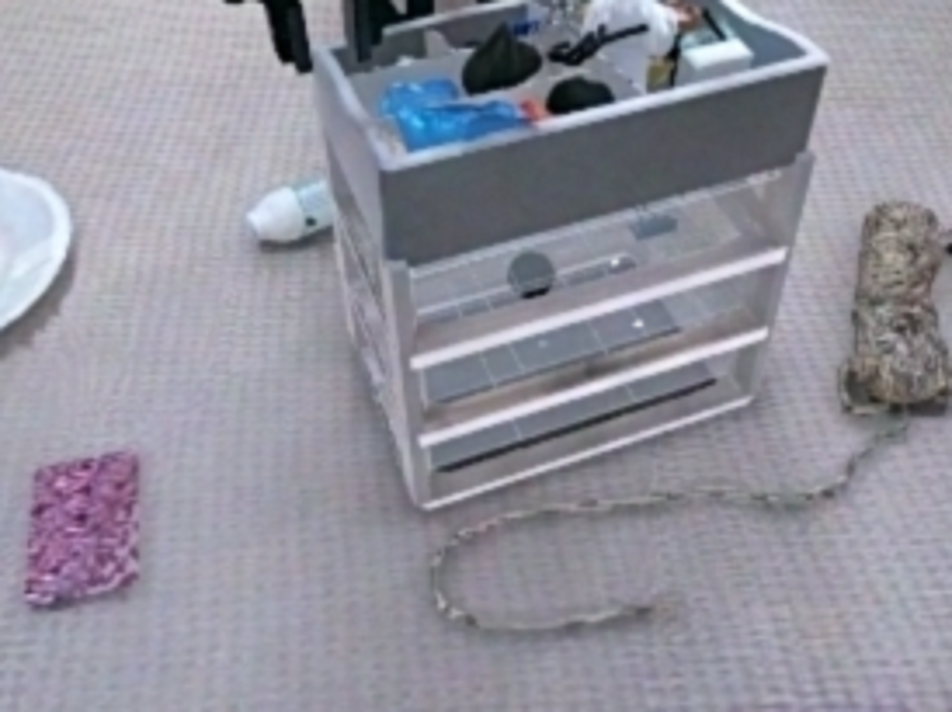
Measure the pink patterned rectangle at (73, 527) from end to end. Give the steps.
True size ≈ 6.0 cm
Edges: (27, 527), (138, 527)
Size in pixels = 138 - 27 = 111 px
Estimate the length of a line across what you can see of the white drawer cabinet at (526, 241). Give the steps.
True size ≈ 27.0 cm
Edges: (340, 279), (809, 185)
Size in pixels = √((809 - 340)² + (279 - 185)²) = 478 px
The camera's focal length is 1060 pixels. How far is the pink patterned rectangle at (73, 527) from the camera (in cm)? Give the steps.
Distance = focal length · true size / size in pixels = 1060 · 6.0 / 111 = 57.3 cm
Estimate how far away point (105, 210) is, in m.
0.78
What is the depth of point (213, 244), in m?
0.75
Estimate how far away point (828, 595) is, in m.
0.55
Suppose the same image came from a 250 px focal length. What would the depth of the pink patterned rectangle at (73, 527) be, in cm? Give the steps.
Distance = focal length · true size / size in pixels = 250 · 6.0 / 111 = 13.5 cm
